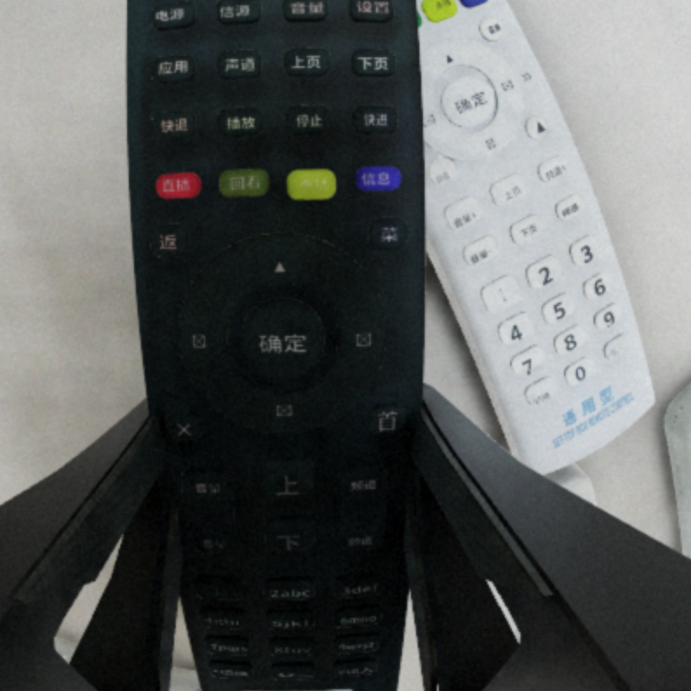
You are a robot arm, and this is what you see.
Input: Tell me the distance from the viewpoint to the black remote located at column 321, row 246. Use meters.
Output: 0.078 m
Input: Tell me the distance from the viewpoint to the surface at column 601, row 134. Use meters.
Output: 0.150 m
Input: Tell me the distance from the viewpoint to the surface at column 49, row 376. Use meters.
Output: 0.154 m
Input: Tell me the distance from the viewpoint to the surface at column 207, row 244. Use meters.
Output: 0.077 m
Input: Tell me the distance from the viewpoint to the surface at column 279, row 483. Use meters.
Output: 0.088 m
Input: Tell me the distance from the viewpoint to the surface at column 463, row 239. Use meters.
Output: 0.133 m
